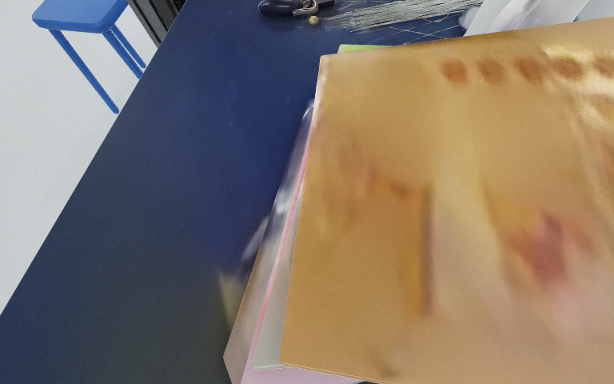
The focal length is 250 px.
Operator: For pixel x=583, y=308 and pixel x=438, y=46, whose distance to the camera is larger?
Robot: pixel x=438, y=46
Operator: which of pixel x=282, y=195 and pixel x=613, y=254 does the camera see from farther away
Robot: pixel x=282, y=195
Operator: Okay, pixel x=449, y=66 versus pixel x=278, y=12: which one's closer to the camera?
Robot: pixel x=449, y=66
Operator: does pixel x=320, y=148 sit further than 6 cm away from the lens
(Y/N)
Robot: Y
